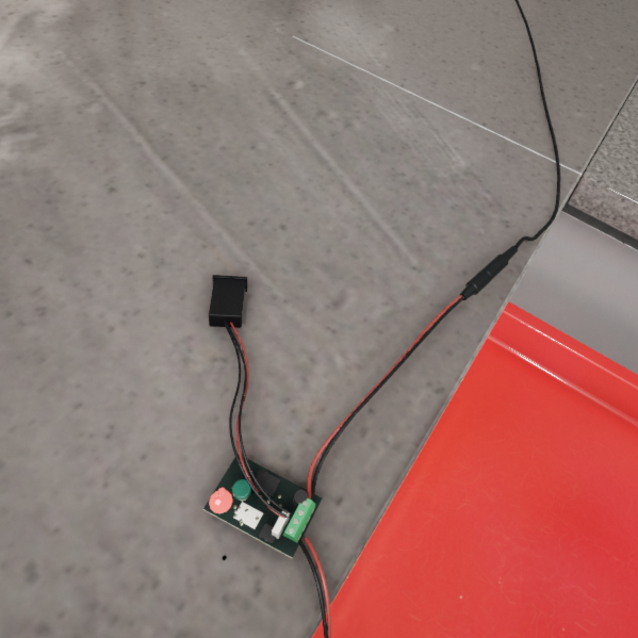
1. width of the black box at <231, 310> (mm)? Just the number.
19
